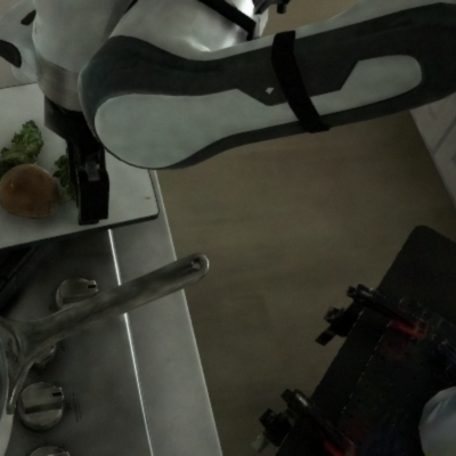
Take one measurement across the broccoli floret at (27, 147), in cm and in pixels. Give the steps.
Real size ≈ 3.5 cm
Opposite edges: (14, 135), (37, 155)
Apparent size = √((37 - 14)² + (155 - 135)²) = 30 px
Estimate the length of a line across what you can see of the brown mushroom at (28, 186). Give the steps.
Real size ≈ 5.6 cm
Opposite edges: (28, 164), (28, 218)
Apparent size = 218 - 164 = 54 px
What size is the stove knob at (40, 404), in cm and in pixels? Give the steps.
Real size ≈ 4.4 cm
Opposite edges: (40, 383), (40, 429)
Apparent size = 429 - 383 = 46 px
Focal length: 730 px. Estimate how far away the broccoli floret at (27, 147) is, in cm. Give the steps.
Depth = focal length · real size / apparent size = 730 · 3.5 / 30 = 85.2 cm
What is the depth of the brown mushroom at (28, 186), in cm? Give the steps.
Depth = focal length · real size / apparent size = 730 · 5.6 / 54 = 75.7 cm
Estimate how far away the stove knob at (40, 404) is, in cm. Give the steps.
Depth = focal length · real size / apparent size = 730 · 4.4 / 46 = 69.8 cm
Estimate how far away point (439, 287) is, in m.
1.097
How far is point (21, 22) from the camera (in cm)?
61.6
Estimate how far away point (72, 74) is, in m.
0.576
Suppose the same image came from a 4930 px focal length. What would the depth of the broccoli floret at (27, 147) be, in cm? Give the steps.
Depth = focal length · real size / apparent size = 4930 · 3.5 / 30 = 575.2 cm
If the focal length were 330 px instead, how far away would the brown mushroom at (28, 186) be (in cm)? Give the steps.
Depth = focal length · real size / apparent size = 330 · 5.6 / 54 = 34.2 cm
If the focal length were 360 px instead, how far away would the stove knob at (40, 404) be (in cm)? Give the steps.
Depth = focal length · real size / apparent size = 360 · 4.4 / 46 = 34.4 cm
